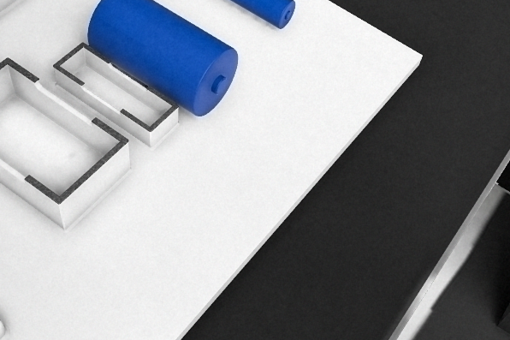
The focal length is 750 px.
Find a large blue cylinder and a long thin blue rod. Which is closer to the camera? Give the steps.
Large blue cylinder: pixel (156, 38), depth ≈ 31.2 cm
Long thin blue rod: pixel (283, 8), depth ≈ 35.5 cm
Comparison: 31.2 < 35.5
Closer: large blue cylinder
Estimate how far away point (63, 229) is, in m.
0.296
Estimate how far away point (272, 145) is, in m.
0.330
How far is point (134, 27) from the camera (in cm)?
31.5
